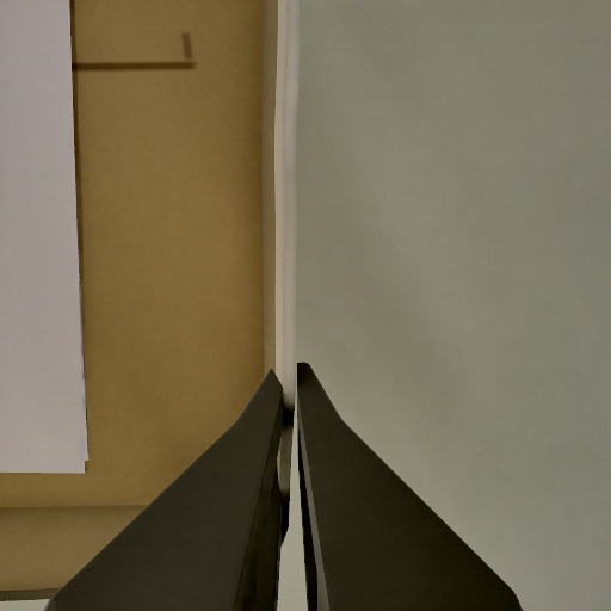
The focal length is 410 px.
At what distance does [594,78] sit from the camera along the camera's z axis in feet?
0.99

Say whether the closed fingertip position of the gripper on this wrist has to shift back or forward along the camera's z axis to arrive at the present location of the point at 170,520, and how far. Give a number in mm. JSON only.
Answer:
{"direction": "back", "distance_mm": 64}

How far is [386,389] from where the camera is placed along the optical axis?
319 mm

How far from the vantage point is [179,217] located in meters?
0.12

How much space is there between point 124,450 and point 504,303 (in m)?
0.29

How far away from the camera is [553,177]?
0.31m

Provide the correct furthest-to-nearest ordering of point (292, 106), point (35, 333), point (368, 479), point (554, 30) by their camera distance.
point (554, 30) → point (35, 333) → point (292, 106) → point (368, 479)

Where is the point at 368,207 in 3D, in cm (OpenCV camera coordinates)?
(4.6, -7.2, 30.5)

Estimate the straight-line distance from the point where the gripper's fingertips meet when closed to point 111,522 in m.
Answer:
0.06

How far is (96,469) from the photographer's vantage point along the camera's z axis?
4.73 inches

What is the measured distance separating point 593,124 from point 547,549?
333 millimetres

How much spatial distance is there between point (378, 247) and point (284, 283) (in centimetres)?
22.9

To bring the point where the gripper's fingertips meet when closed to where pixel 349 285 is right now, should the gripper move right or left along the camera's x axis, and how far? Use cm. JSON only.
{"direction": "right", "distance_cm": 3.6}

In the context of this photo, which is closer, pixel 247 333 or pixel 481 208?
pixel 247 333

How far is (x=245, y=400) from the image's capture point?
0.390 ft

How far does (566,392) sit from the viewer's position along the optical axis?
1.064 feet

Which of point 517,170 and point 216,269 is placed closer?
point 216,269

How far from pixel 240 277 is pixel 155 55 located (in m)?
0.06

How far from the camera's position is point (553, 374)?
32.3cm

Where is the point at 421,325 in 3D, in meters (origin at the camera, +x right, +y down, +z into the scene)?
(0.088, 0.015, 0.315)

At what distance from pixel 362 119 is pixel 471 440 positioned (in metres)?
0.26

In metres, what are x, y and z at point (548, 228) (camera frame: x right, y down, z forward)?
(0.182, -0.058, 0.311)

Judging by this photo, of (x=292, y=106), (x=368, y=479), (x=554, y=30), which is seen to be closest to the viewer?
(x=368, y=479)

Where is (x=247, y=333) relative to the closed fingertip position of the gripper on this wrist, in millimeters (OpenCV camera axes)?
(-12, -13, 1)

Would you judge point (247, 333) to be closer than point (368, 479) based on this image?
No

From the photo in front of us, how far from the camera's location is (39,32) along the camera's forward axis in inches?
4.31

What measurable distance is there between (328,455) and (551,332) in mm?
314
